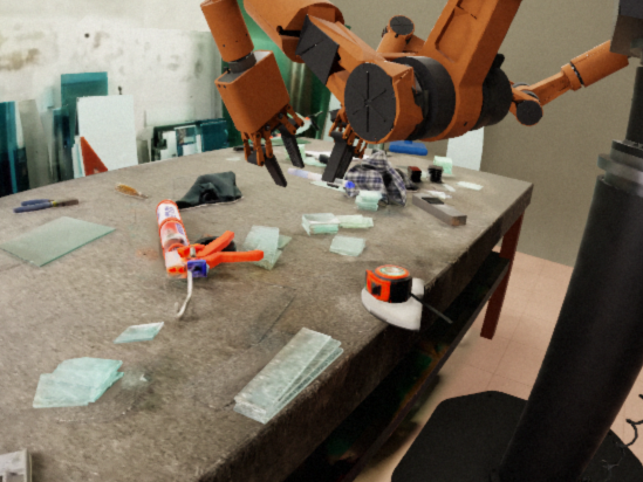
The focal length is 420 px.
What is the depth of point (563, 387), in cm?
53.8
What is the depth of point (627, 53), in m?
0.520
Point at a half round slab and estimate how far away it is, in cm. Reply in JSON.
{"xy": [394, 311], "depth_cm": 59.4}
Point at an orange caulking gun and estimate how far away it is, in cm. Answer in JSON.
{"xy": [176, 254], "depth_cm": 62.2}
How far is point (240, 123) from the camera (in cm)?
51.8
